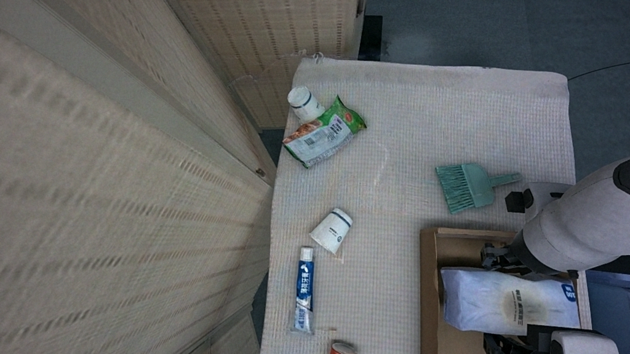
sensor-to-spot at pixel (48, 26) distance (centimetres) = 17.3
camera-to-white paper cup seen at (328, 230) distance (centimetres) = 62.3
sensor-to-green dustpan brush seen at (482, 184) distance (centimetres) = 67.6
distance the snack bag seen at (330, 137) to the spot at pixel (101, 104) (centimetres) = 50.8
